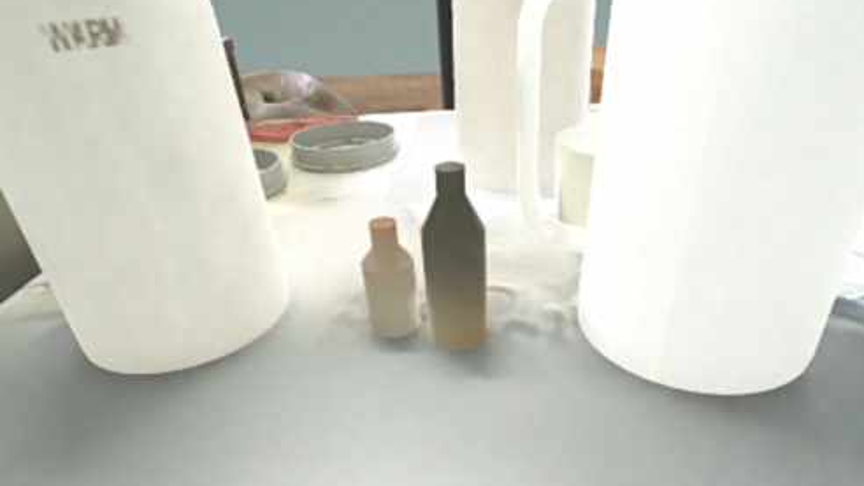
**What's the physical length of the small bottle at x=394, y=258?**
Approx. 3 inches

**wondering how long the dark bottle at x=462, y=292 is**
Approx. 4 inches

**Need the closer of the small bottle at x=394, y=258 and the grey ring at x=343, y=142 to the camera.**
The small bottle

**For this image, determine the depth of the dark bottle at x=462, y=292.**
Approx. 11 inches

**Q: distance between the small bottle at x=394, y=258 and the dark bottle at x=462, y=292?**
Approx. 2 inches

**Before I pick it up, is the dark bottle at x=462, y=292 wider than 2 inches?**
No

